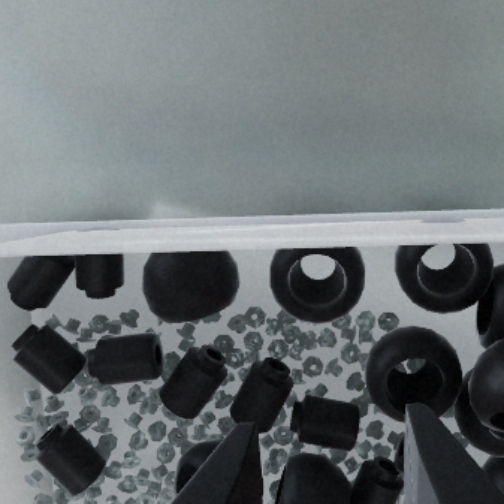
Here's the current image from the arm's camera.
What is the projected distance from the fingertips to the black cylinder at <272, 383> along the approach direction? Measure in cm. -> 2.6
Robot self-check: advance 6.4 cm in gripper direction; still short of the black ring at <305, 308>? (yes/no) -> no
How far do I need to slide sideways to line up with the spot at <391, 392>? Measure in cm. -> 1.1 right
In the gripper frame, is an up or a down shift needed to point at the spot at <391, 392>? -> down
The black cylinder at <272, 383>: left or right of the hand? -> left
